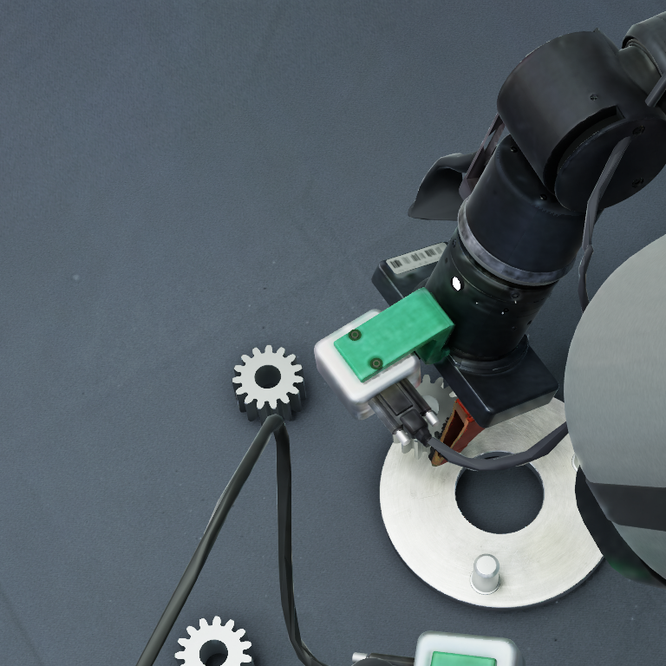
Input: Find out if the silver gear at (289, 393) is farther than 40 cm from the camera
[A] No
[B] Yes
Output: [B]
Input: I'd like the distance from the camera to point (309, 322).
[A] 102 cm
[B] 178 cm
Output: [A]
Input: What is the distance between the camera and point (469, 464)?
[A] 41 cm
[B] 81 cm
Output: [B]
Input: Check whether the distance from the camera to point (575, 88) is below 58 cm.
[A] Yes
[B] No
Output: [B]
